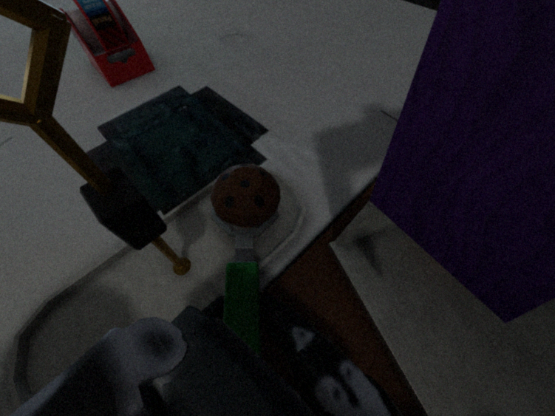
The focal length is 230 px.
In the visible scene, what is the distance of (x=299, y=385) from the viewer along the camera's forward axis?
0.288 ft

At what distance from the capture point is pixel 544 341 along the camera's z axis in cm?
15.9

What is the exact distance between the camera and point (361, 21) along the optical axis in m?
0.368

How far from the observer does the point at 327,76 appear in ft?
0.945

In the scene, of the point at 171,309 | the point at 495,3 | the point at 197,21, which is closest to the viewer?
the point at 495,3

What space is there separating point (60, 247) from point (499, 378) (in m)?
0.288

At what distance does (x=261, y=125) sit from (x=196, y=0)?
0.337 m

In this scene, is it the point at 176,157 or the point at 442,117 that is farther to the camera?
the point at 176,157

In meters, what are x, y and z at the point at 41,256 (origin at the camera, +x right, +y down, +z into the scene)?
(-0.176, 0.036, 0.147)

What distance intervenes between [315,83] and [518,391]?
294 mm

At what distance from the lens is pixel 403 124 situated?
0.089m

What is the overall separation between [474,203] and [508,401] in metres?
0.134

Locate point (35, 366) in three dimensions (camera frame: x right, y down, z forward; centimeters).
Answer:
(-14.2, 9.2, 11.7)

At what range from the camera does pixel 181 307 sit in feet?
0.469

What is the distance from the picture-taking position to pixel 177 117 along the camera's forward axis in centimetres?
22.9

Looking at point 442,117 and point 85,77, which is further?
point 85,77

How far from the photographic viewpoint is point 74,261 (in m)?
0.149
